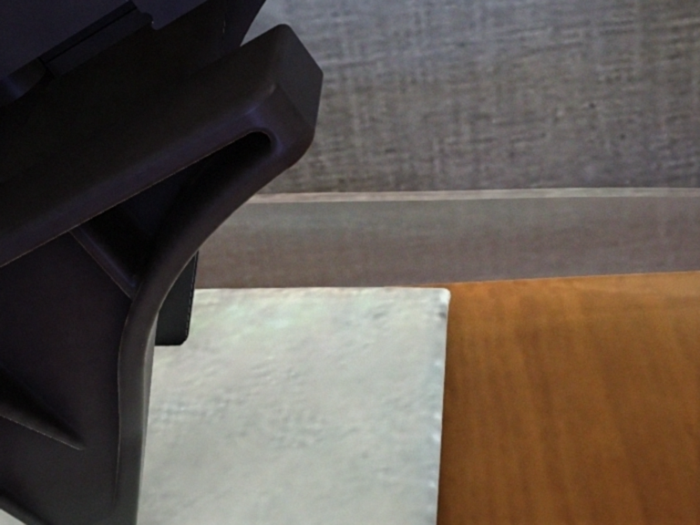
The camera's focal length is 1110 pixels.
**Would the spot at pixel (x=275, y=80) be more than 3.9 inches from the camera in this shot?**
Yes

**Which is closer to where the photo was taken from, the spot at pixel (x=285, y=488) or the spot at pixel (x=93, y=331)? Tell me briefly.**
That would be the spot at pixel (x=93, y=331).

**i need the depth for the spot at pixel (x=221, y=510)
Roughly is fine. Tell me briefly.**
I'd say 9 inches.

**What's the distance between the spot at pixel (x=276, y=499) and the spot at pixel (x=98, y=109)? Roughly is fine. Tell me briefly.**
Around 4 inches, point to point.

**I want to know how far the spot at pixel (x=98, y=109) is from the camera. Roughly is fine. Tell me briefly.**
I'd say 9 inches.

